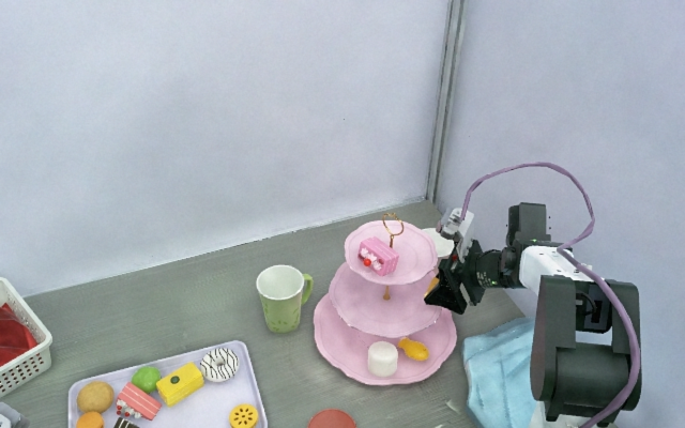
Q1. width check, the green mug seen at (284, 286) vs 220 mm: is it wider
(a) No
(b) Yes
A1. (a) No

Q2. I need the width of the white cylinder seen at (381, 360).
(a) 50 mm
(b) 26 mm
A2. (a) 50 mm

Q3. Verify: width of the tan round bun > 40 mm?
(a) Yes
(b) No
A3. (a) Yes

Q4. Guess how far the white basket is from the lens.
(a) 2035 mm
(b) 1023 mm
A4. (b) 1023 mm

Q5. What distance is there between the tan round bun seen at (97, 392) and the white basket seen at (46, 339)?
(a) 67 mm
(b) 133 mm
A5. (b) 133 mm

